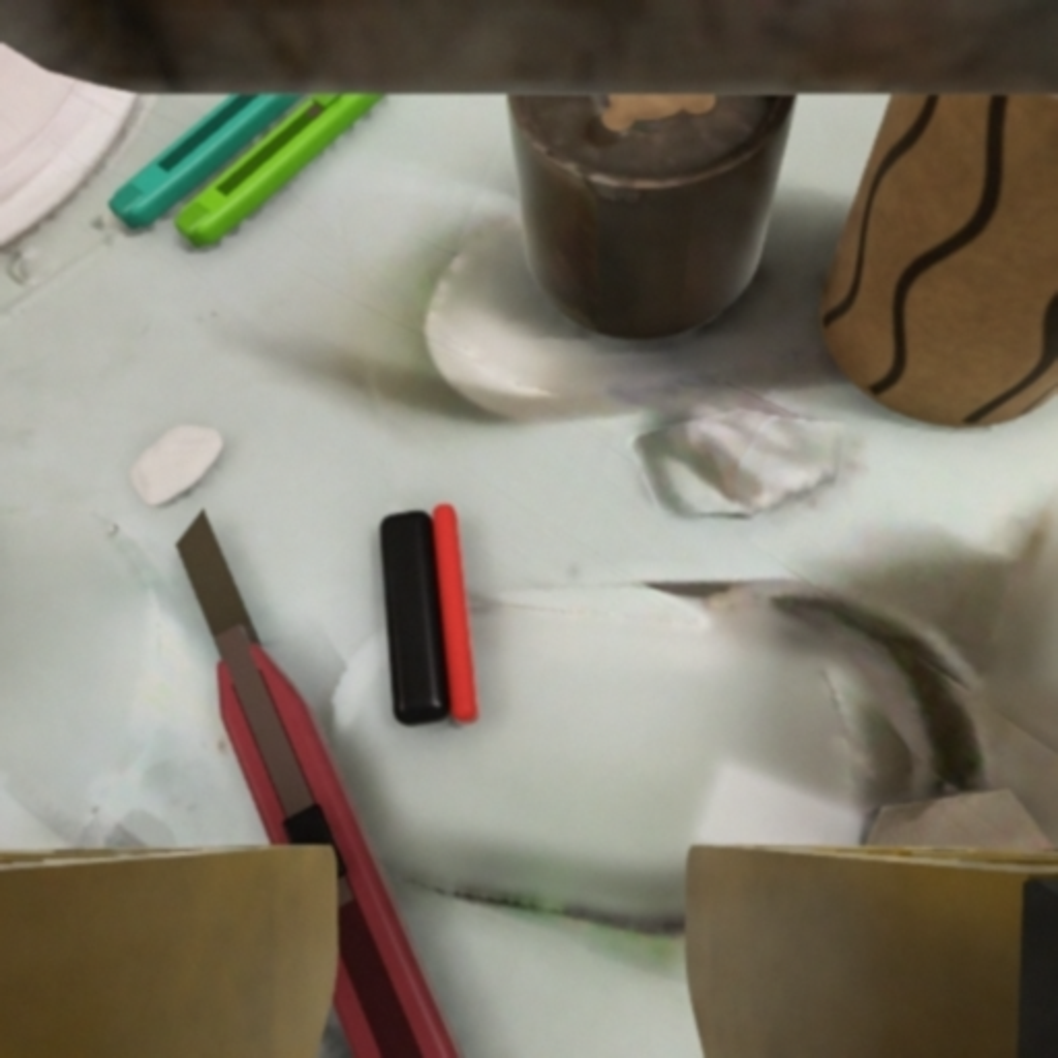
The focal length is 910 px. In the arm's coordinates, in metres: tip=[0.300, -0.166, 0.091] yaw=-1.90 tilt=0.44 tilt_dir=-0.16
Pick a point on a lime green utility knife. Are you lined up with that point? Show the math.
Lime green utility knife: pixel (282, 166)
Where the gripper would land: (564, 900)
Error right in the picture ~ -0.082 m
Error up in the picture ~ 0.207 m
Picture right, in the arm's axes = (cos(yaw), sin(yaw)) = (cos(-1.90), sin(-1.90)) = (-0.323, -0.946)
Picture up, in the arm's axes = (-sin(yaw), cos(yaw)) = (0.946, -0.323)
Move = error right * picture right + error up * picture up = -0.082 * (-0.323, -0.946) + 0.207 * (0.946, -0.323) = (0.222, 0.011) m
Target = tip + move = (0.300, -0.166) + (0.222, 0.011) = (0.522, -0.155) m
Distance to move = sqrt(0.222**2 + 0.011**2) = 0.222 m
Lined up (within 0.02 m)? 0.222 >= 0.02, so no
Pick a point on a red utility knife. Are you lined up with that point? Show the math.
Red utility knife: pixel (304, 794)
Where the gripper would land: (564, 900)
Error right in the picture ~ -0.056 m
Error up in the picture ~ 0.022 m
Picture right, in the arm's axes = (cos(yaw), sin(yaw)) = (cos(-1.90), sin(-1.90)) = (-0.323, -0.946)
Picture up, in the arm's axes = (-sin(yaw), cos(yaw)) = (0.946, -0.323)
Move = error right * picture right + error up * picture up = -0.056 * (-0.323, -0.946) + 0.022 * (0.946, -0.323) = (0.039, 0.046) m
Target = tip + move = (0.300, -0.166) + (0.039, 0.046) = (0.339, -0.120) m
Distance to move = sqrt(0.039**2 + 0.046**2) = 0.060 m
Lined up (within 0.02 m)? 0.060 >= 0.02, so no
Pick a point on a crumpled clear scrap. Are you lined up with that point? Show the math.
Crumpled clear scrap: pixel (732, 449)
Where the gripper would land: (564, 900)
Error right in the picture ~ 0.044 m
Error up in the picture ~ 0.105 m
Picture right, in the arm's axes = (cos(yaw), sin(yaw)) = (cos(-1.90), sin(-1.90)) = (-0.323, -0.946)
Picture up, in the arm's axes = (-sin(yaw), cos(yaw)) = (0.946, -0.323)
Move = error right * picture right + error up * picture up = 0.044 * (-0.323, -0.946) + 0.105 * (0.946, -0.323) = (0.085, -0.076) m
Target = tip + move = (0.300, -0.166) + (0.085, -0.076) = (0.385, -0.242) m
Distance to move = sqrt(0.085**2 + (-0.076)**2) = 0.114 m
Lined up (within 0.02 m)? 0.114 >= 0.02, so no
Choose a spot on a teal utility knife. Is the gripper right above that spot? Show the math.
Teal utility knife: pixel (203, 137)
Where the gripper would land: (564, 900)
Error right in the picture ~ -0.107 m
Error up in the picture ~ 0.218 m
Picture right, in the arm's axes = (cos(yaw), sin(yaw)) = (cos(-1.90), sin(-1.90)) = (-0.323, -0.946)
Picture up, in the arm's axes = (-sin(yaw), cos(yaw)) = (0.946, -0.323)
Move = error right * picture right + error up * picture up = -0.107 * (-0.323, -0.946) + 0.218 * (0.946, -0.323) = (0.241, 0.031) m
Target = tip + move = (0.300, -0.166) + (0.241, 0.031) = (0.541, -0.135) m
Distance to move = sqrt(0.241**2 + 0.031**2) = 0.243 m
Lined up (within 0.02 m)? 0.243 >= 0.02, so no
